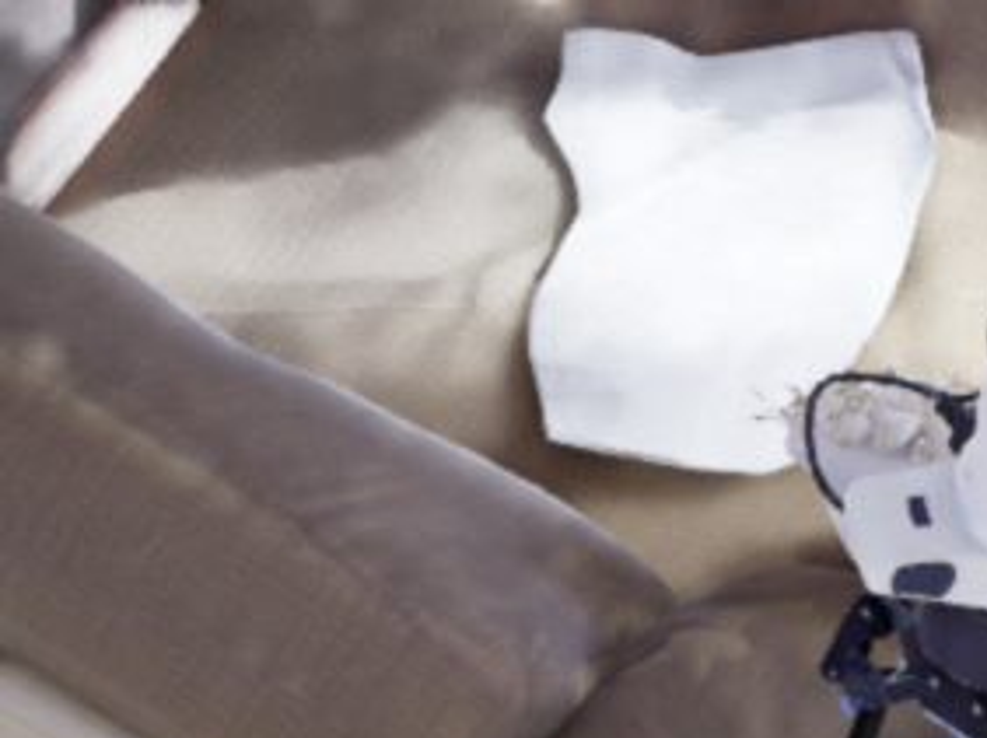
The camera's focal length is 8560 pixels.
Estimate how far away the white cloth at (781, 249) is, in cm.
496.0
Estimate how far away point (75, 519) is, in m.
4.384
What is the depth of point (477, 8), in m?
5.039
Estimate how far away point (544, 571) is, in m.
4.481
